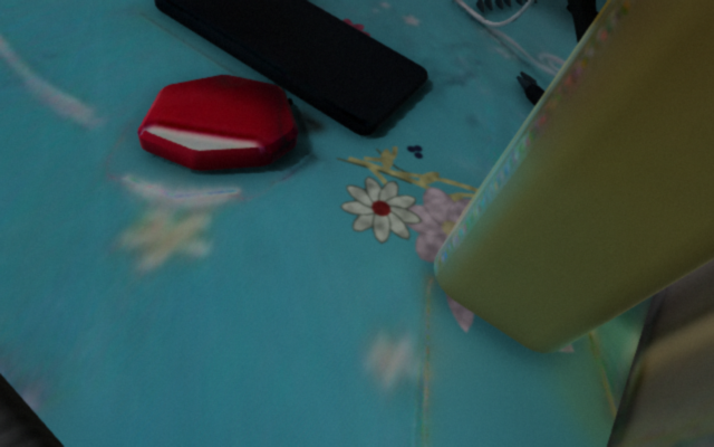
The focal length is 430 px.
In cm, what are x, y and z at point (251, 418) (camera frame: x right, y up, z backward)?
(-3.8, -7.0, -15.5)

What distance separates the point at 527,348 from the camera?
0.20m

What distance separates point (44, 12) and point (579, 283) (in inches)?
12.49

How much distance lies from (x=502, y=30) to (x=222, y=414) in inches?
14.27

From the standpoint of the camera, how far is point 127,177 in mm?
202

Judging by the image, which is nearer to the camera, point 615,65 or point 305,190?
point 615,65

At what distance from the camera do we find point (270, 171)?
223 millimetres

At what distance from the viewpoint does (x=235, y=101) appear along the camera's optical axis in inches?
8.95

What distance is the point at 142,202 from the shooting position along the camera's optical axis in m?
0.20

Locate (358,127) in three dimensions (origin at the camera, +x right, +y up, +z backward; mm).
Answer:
(1, 55, -248)

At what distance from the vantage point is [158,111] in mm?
211

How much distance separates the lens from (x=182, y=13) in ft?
0.89

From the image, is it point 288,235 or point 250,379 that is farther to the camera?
point 288,235

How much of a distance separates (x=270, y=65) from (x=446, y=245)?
154 millimetres

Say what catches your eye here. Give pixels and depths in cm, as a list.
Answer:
- white cord (518, 13): 30.7 cm
- black rectangular slab (321, 74): 26.4 cm

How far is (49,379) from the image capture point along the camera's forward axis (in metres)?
0.15

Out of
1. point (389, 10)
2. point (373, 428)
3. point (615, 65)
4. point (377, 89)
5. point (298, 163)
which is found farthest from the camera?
point (389, 10)

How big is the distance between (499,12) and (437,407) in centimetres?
35.5
